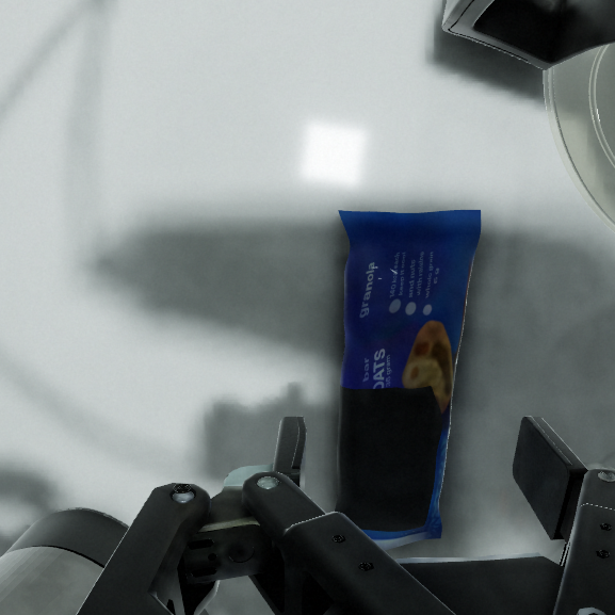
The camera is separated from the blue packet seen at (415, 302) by 19 centimetres.
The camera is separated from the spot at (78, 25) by 18 centimetres.
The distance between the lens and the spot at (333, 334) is 21 centimetres.
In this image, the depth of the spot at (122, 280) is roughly 20 centimetres.
